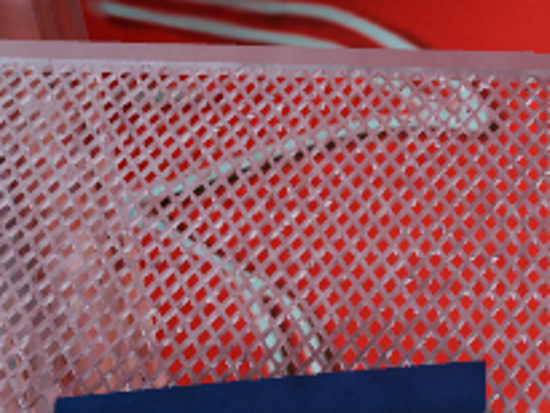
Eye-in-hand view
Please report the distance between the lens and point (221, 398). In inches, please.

9.3

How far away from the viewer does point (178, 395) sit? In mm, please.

237

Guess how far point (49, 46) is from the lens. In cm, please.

30.3

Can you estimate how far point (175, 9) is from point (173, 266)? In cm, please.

13.2

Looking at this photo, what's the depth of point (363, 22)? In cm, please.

38.1

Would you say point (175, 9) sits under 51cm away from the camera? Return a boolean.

True

